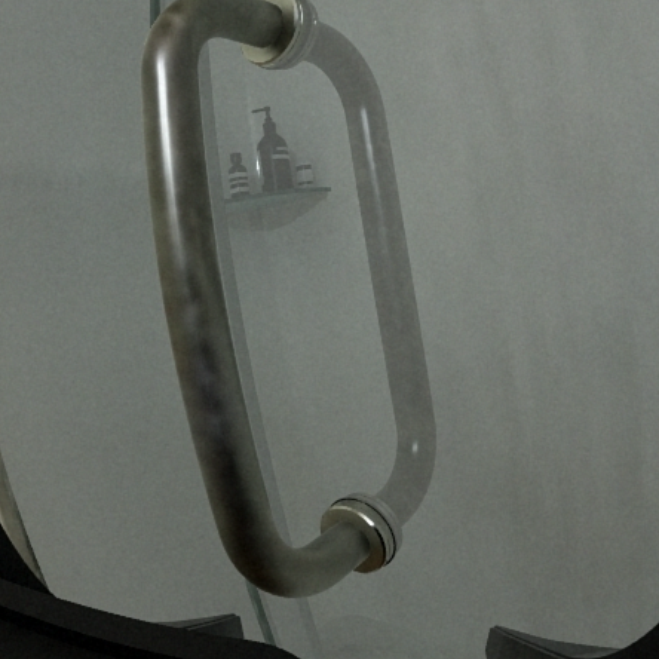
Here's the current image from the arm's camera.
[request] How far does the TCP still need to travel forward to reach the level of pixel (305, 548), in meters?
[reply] 0.042 meters.
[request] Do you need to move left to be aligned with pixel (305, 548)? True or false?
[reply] True.
